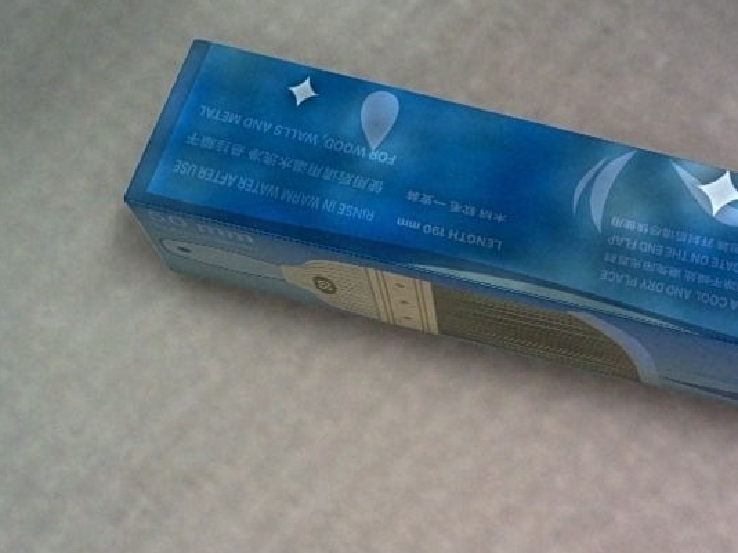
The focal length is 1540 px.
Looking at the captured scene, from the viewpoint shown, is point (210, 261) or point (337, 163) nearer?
point (337, 163)

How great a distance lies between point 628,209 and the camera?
37.0 centimetres

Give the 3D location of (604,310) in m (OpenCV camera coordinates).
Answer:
(0.055, 0.008, 0.363)

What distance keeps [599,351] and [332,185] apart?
0.08 meters

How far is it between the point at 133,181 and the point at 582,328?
117 mm

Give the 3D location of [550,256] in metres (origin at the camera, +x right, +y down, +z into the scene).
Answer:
(0.043, -0.005, 0.368)

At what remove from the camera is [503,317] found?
0.39 metres

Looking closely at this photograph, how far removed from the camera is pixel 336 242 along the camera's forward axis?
37.4cm

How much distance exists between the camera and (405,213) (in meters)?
0.38

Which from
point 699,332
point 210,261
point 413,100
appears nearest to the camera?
point 699,332

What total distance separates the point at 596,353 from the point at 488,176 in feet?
0.18

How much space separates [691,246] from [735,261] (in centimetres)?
1.1

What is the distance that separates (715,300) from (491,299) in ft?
0.17

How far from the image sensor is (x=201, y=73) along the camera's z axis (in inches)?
15.46

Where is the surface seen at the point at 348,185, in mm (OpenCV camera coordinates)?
(-5, -22, 379)

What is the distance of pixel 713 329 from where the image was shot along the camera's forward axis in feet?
1.18

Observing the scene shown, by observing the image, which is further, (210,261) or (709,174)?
(210,261)

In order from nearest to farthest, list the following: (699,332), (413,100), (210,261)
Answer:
(699,332)
(413,100)
(210,261)

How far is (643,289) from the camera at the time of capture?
36.4cm

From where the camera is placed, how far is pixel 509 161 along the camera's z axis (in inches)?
14.85

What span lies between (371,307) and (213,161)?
6.1 centimetres

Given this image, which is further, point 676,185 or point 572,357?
point 572,357

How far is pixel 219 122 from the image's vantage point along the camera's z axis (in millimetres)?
388
